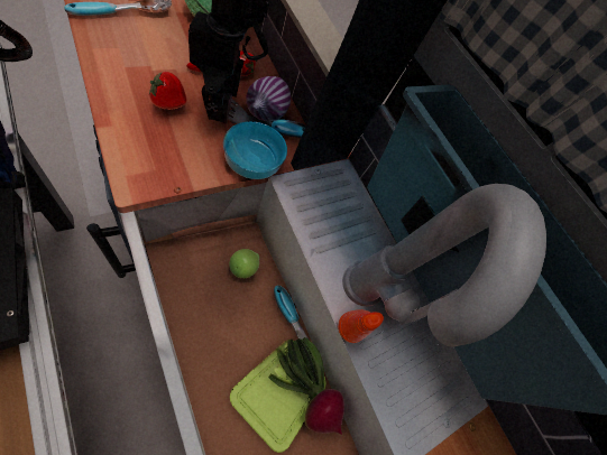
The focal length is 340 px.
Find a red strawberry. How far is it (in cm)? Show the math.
Position in the image: (164, 90)
Endpoints: (149, 96), (182, 85)
Apparent span = sqrt((182 - 149)**2 + (96 - 85)**2) = 35 px
Real span ~ 3.8 cm
Depth = focal length * real span / apparent span = 340 * 3.8 / 35 = 36.9 cm
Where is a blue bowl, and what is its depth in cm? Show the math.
Position in the image: (248, 139)
Endpoints: (224, 150), (286, 150)
Apparent span = 286 - 224 = 62 px
Real span ~ 7.3 cm
Depth = focal length * real span / apparent span = 340 * 7.3 / 62 = 40.0 cm
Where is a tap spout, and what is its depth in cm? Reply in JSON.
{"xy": [507, 240], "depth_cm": 17.0}
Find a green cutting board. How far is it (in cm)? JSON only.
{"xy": [277, 409], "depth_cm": 37.6}
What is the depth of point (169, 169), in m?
0.38
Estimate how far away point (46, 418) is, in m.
0.25
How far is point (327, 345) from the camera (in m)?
0.38
